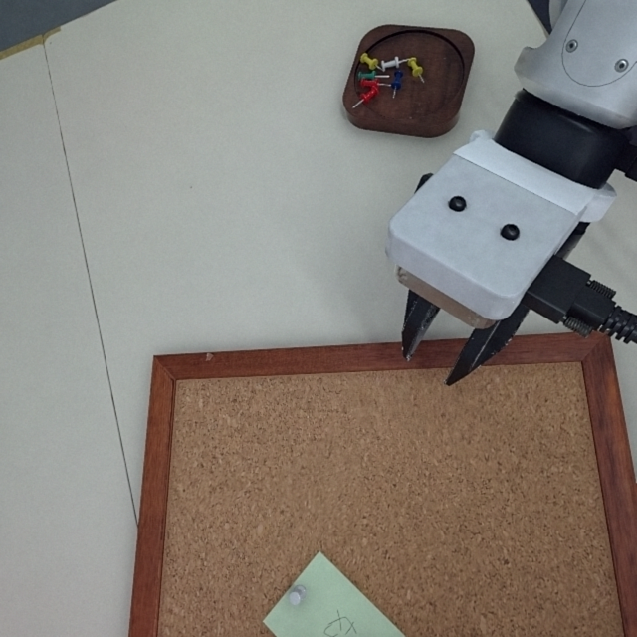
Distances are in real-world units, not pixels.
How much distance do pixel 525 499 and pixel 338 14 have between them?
405 millimetres

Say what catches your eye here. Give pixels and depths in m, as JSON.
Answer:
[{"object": "brown tray", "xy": [447, 78], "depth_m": 0.398}]

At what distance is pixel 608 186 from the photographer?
22.2 centimetres

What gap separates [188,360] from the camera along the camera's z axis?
0.364 metres

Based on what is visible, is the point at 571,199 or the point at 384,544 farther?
the point at 384,544

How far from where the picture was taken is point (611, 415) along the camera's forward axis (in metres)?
0.304

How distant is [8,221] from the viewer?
17.79 inches

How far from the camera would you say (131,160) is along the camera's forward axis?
44.7 centimetres

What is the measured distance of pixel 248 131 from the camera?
433 millimetres

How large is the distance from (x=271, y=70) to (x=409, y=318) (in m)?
0.289

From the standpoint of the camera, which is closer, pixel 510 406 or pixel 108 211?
pixel 510 406

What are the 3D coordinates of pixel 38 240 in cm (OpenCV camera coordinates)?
(-23.4, -6.5, 44.0)

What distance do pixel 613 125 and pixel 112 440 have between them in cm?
35.0

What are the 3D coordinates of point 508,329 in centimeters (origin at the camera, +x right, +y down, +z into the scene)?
(8.9, 0.5, 24.9)

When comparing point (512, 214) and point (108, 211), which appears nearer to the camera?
point (512, 214)

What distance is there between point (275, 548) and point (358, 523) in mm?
54

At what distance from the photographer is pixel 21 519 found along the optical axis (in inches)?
14.60

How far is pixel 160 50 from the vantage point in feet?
1.567
